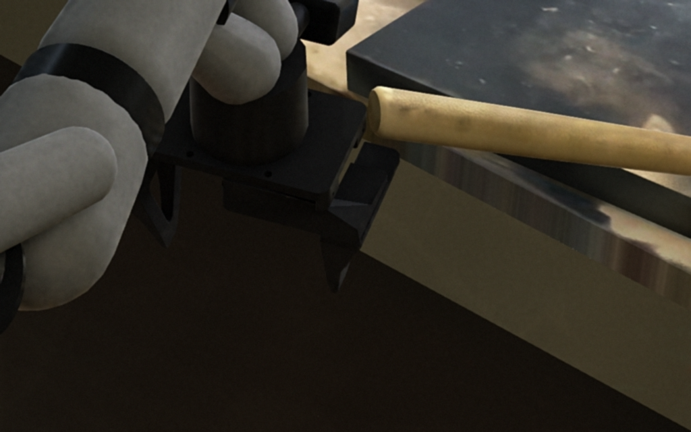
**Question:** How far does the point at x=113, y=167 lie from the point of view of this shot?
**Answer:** Roughly 3.4 ft

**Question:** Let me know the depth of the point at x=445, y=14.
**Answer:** Roughly 5.1 ft

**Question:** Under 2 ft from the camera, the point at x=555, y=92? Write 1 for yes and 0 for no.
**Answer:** 0

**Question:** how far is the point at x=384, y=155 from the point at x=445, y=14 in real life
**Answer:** Roughly 0.8 ft

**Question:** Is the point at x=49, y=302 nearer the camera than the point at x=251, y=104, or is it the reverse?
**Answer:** The point at x=49, y=302

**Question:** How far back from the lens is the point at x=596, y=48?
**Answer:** Roughly 5.1 ft

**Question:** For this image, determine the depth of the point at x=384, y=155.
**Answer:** Roughly 4.4 ft

